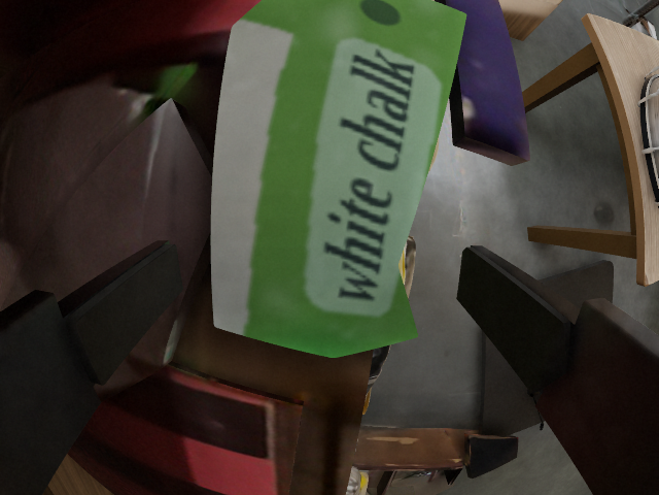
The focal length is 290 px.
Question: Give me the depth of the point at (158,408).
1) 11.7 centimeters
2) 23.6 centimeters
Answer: 1

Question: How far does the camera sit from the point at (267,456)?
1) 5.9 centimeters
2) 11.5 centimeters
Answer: 2

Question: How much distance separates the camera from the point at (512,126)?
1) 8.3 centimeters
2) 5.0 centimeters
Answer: 1

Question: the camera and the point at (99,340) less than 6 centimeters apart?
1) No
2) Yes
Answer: 2

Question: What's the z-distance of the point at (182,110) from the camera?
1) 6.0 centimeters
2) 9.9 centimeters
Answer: 2

